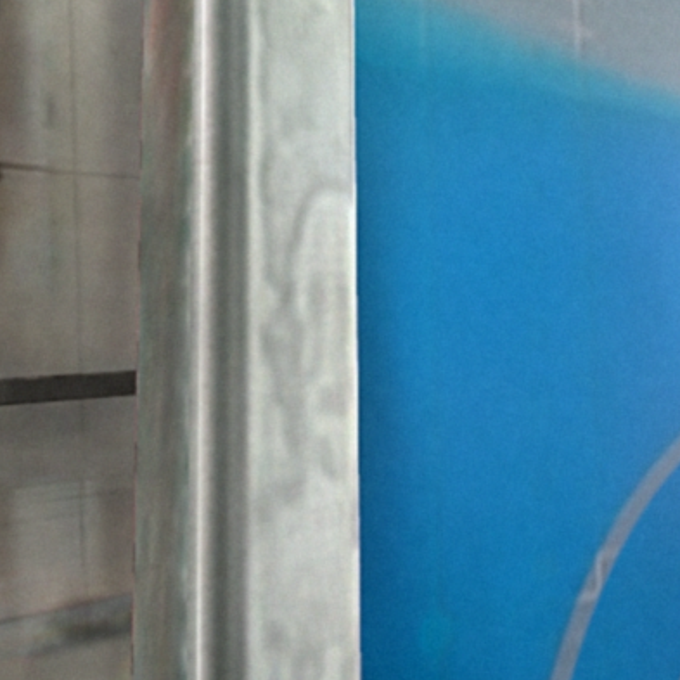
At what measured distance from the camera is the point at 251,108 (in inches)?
4.52

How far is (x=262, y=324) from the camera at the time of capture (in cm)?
11.6

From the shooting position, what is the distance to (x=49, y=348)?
88.7cm

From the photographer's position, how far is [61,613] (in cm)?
89.8

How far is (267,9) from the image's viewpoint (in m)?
0.117

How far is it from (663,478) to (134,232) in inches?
33.81

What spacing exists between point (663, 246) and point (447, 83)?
0.095m

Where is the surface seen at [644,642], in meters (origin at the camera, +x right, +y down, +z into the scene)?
(0.083, 0.085, 0.219)

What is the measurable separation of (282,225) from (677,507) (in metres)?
0.171

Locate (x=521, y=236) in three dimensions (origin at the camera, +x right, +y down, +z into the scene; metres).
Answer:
(0.047, -0.029, 0.194)

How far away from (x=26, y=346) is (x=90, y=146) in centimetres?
30.1

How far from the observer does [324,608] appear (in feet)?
0.401

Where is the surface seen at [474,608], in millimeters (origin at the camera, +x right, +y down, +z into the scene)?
(31, 65, 180)

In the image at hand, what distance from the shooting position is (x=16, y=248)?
860 mm

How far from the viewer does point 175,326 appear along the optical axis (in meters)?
0.113

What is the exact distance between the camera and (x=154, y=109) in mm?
123

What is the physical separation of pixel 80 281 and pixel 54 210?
0.105 m
